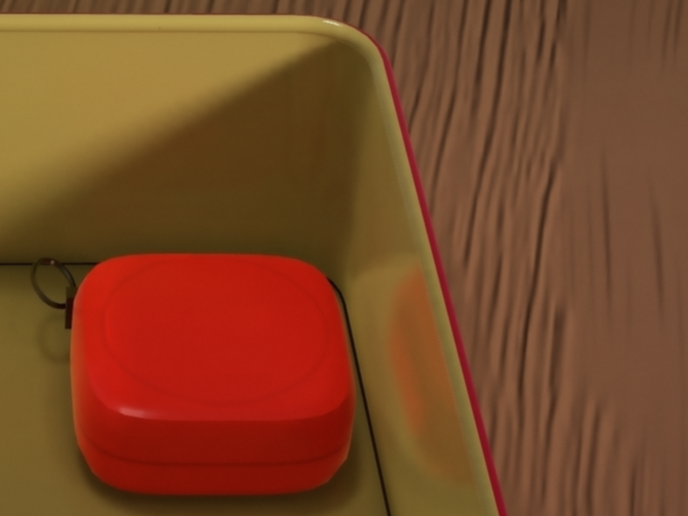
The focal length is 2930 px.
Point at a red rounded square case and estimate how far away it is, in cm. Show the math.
Pixel: (246, 393)
Opposite edges: (70, 374), (353, 374)
Apparent size = 353 − 70 = 283 px
Physical size ≈ 4.7 cm
Distance from the camera = focal length × physical size ÷ apparent size = 2930 × 4.7 ÷ 283 = 48.7 cm
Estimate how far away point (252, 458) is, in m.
0.48
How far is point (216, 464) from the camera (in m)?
0.48
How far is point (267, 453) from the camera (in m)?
0.48
